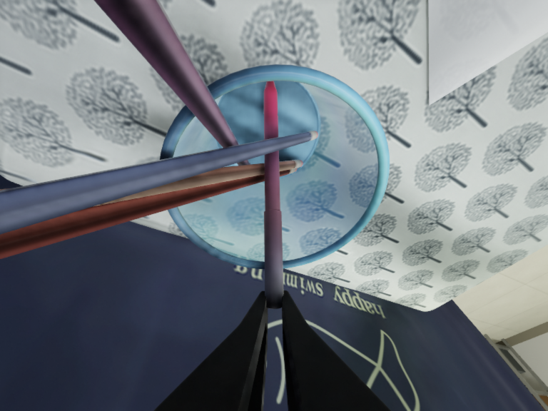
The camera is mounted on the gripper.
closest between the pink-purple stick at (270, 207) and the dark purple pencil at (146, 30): dark purple pencil
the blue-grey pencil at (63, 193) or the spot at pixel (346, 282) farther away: spot at pixel (346, 282)
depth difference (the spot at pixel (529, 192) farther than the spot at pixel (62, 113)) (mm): 73
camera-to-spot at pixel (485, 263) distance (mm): 288
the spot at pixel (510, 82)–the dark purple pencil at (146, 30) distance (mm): 244
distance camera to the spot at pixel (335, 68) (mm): 140
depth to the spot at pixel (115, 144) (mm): 159
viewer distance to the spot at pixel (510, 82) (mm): 153
